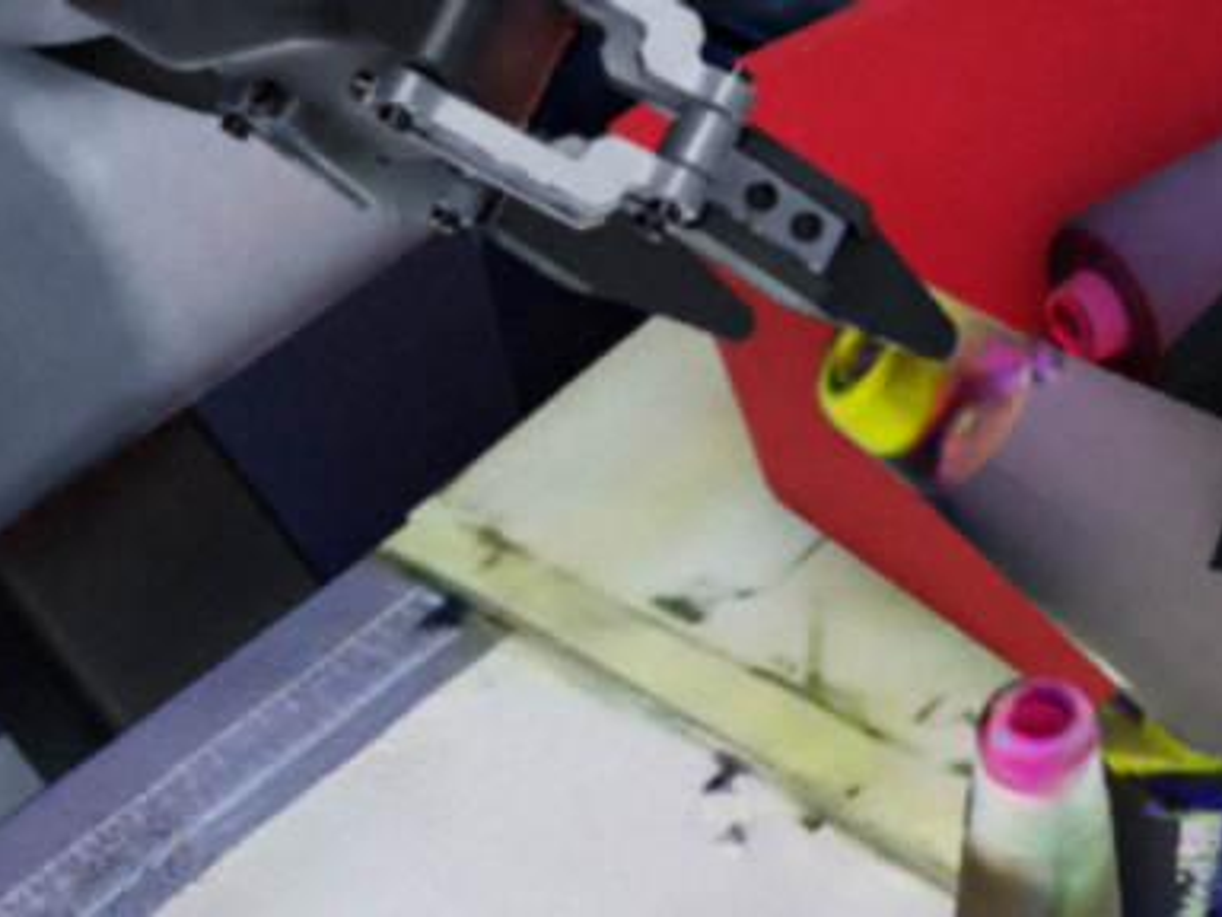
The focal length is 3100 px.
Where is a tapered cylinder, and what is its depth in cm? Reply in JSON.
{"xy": [1064, 829], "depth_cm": 69.6}
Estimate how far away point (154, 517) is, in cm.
135.9
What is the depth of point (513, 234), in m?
0.589
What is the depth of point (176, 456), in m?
1.372
